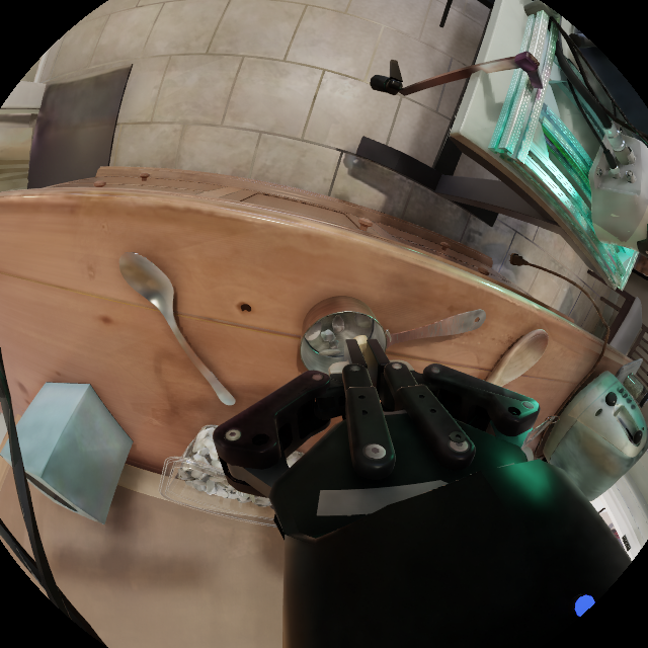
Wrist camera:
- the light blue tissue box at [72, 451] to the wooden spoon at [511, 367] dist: 48.9 centimetres
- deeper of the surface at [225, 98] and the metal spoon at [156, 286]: The surface at [225, 98]
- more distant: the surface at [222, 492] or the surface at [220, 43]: The surface at [220, 43]
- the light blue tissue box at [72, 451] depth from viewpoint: 17.0 centimetres
